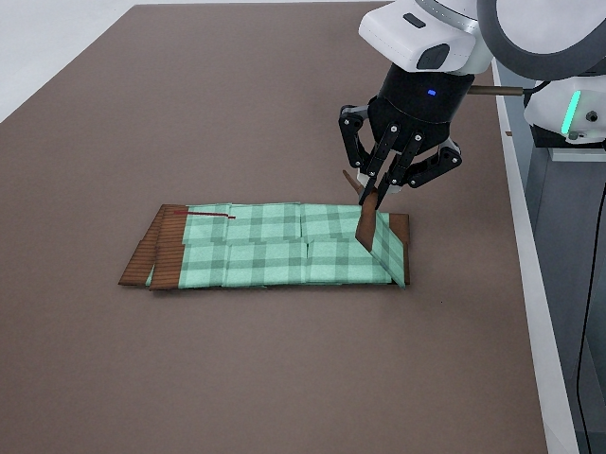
Operator: What's farther from the viewpoint: the spot at 245,63 or the folded checked cloth located at 291,233?
Robot: the spot at 245,63
Operator: Measure how much further back the spot at 420,189 is relative to the spot at 45,404. Answer in centimeters.
Robot: ~23.5 cm
Operator: Okay, how far behind the spot at 345,290 does the spot at 23,208 sit? Answer in centimeters.
Robot: ~16.6 cm
